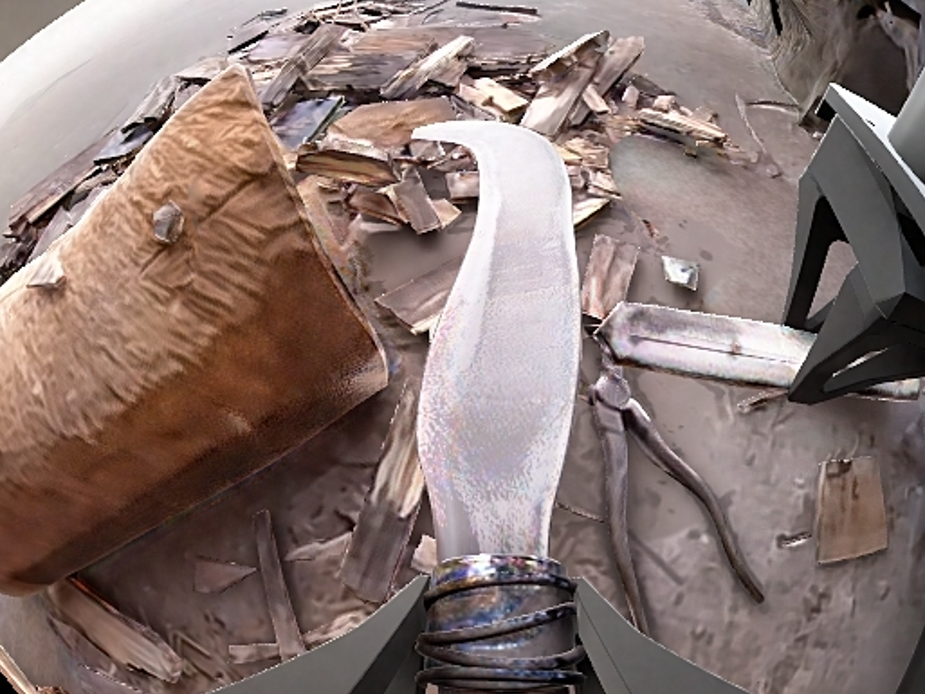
Query: What's the image-vertical offset of the wood strip at [285, 619] from the gripper's line in the wrist camera? Tell me briefly.
Result: 10.0 cm down in the tool frame.
Query: How far should you strafe to line up with the wood strip at [285, 619]? Tell me briefly.
Result: 11.4 cm left to line up with the wood strip at [285, 619].
Query: How should I move — left/right, up/down — so the gripper aims at the wooden chopping log at [74, 370]? Tell me briefly.
Result: Move 17.9 cm left and 4.0 cm up.
Query: Tell me how much farther the gripper must advance to line up with the wooden chopping log at [74, 370]. Tell me briefly.
Result: 2.9 cm from the fingertips.
